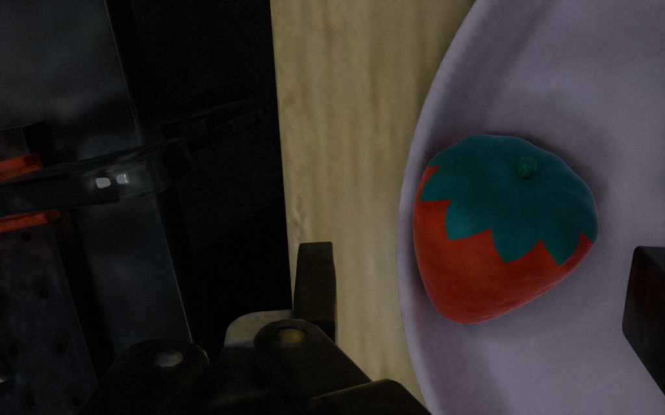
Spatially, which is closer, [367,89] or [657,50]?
[657,50]

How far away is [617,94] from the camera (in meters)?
0.194

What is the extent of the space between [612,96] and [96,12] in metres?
0.185

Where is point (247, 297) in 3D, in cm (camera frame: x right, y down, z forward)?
(-5.5, 5.9, 49.3)

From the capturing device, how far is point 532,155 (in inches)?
7.46

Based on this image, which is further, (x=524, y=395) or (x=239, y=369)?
(x=524, y=395)

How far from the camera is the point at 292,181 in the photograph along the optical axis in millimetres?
236

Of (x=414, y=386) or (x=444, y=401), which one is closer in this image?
(x=444, y=401)

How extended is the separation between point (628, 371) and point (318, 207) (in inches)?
4.00

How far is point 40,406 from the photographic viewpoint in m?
0.333

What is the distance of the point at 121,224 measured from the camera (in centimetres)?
30.6

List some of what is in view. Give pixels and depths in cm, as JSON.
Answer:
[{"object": "red toy strawberry", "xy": [492, 264], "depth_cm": 17.5}]

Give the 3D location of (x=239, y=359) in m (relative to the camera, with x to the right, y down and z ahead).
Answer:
(-0.015, 0.025, 0.124)

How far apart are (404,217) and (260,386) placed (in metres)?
0.093

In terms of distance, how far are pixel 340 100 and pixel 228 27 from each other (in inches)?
36.83

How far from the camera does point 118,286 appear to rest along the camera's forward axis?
0.316 m

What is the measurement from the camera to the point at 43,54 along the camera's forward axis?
11.52 inches

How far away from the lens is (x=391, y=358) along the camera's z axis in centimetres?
24.4
